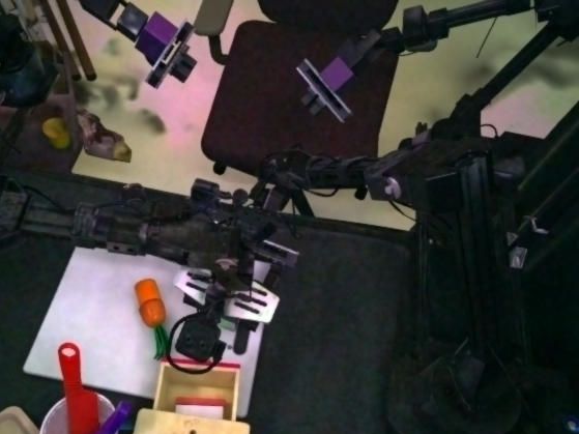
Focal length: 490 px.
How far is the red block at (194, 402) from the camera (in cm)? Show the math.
Actual size ≈ 7.5 cm
Edge pixels: (175, 402), (225, 404)
Size in pixels = √((225 - 175)² + (404 - 402)²) = 50 px
Distance from the camera = focal length · actual size / size in pixels = 490 · 7.5 / 50 = 73.5 cm
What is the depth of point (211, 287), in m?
0.639
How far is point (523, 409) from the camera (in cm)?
69.6
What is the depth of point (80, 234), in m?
0.556
